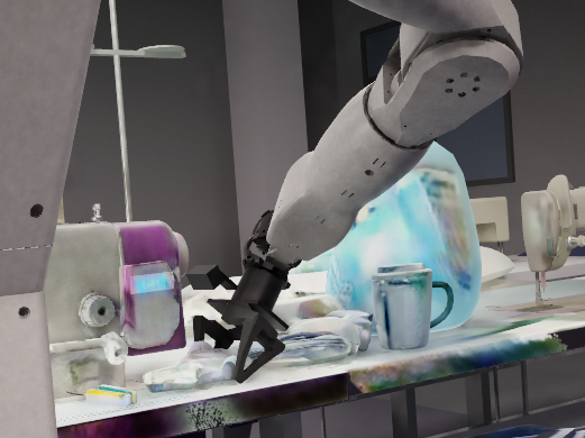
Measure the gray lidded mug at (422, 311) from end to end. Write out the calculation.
Real size ≈ 11.7 cm
Edge pixels: (375, 315), (451, 309)
Size in pixels = √((451 - 375)² + (315 - 309)²) = 76 px
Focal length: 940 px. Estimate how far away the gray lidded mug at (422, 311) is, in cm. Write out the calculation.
Distance = focal length · real size / size in pixels = 940 · 11.7 / 76 = 144.7 cm
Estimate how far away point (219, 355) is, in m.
1.230
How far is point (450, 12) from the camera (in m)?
0.839
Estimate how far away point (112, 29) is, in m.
1.572
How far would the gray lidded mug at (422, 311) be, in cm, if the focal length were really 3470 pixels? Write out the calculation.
Distance = focal length · real size / size in pixels = 3470 · 11.7 / 76 = 534.2 cm
